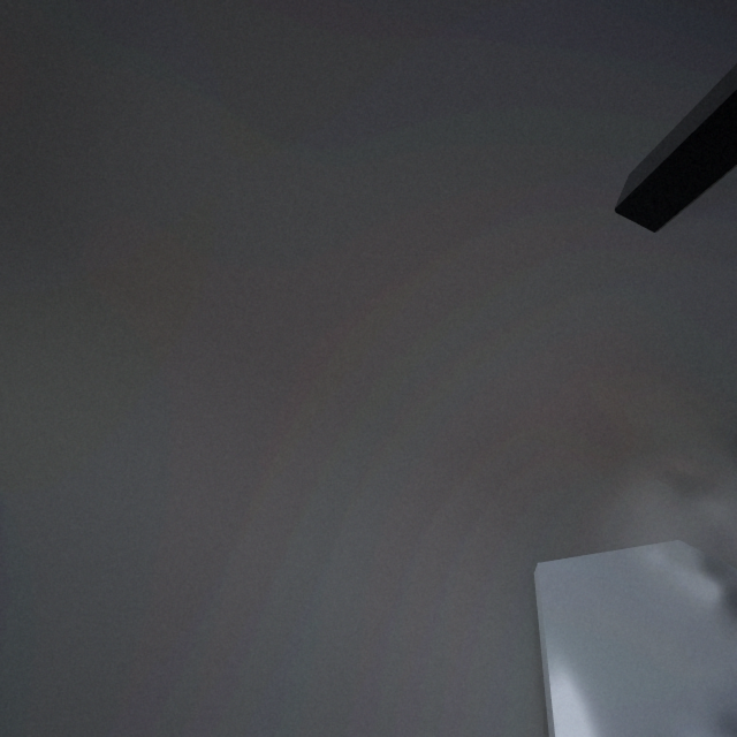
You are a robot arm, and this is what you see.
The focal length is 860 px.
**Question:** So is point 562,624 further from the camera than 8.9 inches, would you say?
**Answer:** yes

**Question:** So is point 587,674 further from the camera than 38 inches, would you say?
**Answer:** no

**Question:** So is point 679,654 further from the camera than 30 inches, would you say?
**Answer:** no

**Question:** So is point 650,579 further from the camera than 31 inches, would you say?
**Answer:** no

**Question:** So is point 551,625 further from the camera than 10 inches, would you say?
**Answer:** yes

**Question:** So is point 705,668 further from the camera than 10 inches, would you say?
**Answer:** yes

